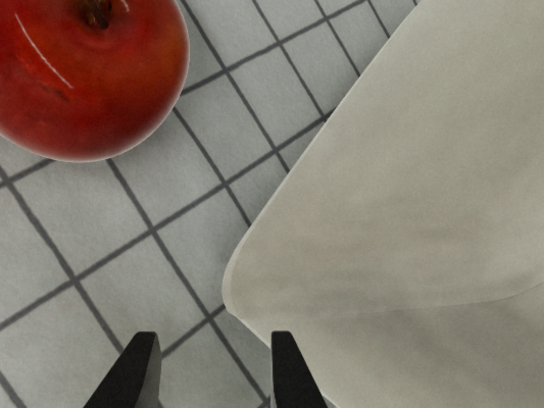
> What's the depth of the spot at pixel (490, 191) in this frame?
10.9 centimeters.
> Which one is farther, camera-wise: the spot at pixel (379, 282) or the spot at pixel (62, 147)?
The spot at pixel (62, 147).
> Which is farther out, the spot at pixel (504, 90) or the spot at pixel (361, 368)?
The spot at pixel (361, 368).
